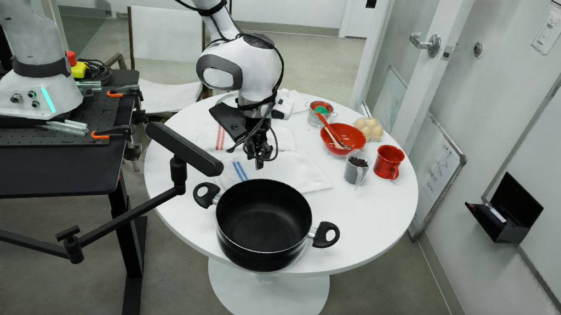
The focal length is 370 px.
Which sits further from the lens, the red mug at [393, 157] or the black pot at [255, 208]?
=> red mug
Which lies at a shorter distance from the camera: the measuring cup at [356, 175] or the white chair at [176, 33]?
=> measuring cup
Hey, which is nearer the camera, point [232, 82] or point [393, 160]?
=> point [232, 82]
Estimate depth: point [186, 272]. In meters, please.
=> 1.7
